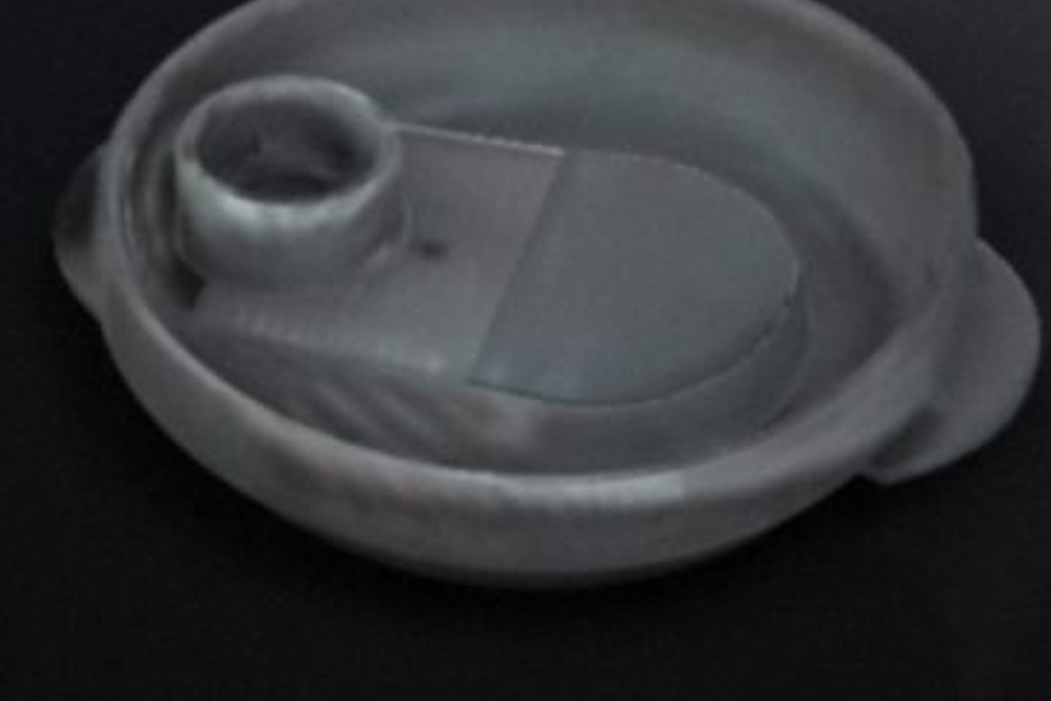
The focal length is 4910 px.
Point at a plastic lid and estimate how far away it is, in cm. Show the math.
Location: (600, 241)
Edge pixels: (151, 412), (937, 95)
Span in pixels = sqrt((937 - 151)^2 + (412 - 95)^2) = 848 px
Physical span ≈ 8.8 cm
Distance from the camera = focal length * physical span / span in pixels = 4910 * 8.8 / 848 = 51.0 cm
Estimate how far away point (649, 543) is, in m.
0.456
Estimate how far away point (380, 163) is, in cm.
48.8
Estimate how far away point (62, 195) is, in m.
0.521
